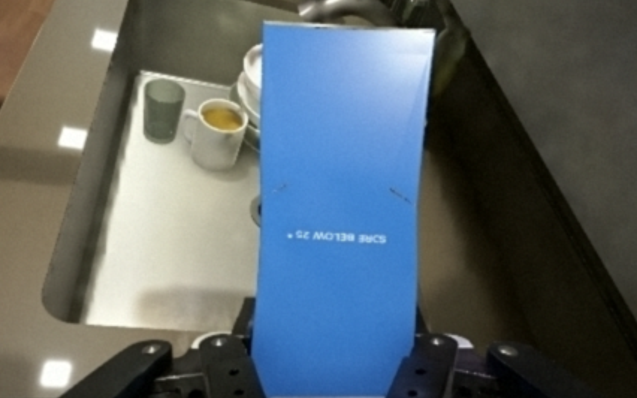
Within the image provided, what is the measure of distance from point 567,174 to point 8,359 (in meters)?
0.60

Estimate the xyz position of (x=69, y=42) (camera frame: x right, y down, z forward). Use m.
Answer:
(-0.337, -0.212, 0.741)

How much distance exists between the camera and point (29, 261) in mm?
498

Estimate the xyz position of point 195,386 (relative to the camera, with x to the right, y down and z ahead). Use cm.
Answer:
(-3.4, 5.2, 15.1)

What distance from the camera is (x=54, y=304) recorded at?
582 mm

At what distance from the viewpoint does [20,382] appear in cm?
42.4

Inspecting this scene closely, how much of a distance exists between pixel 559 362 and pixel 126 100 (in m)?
0.85

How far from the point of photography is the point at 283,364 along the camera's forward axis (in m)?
0.16

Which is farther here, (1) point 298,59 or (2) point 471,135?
(2) point 471,135

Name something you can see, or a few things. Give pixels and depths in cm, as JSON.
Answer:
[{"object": "mug", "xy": [213, 127], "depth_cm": 90.1}, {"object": "glass", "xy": [159, 120], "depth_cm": 93.2}]

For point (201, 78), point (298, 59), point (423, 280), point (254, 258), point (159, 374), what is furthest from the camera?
point (201, 78)

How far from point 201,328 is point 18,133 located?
0.33 meters

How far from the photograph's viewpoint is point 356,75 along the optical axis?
6.66 inches

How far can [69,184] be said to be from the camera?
22.53 inches

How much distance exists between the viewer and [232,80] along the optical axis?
3.768 feet

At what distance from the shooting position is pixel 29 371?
0.43 m

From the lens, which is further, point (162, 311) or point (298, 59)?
point (162, 311)

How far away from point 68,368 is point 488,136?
1.956 feet
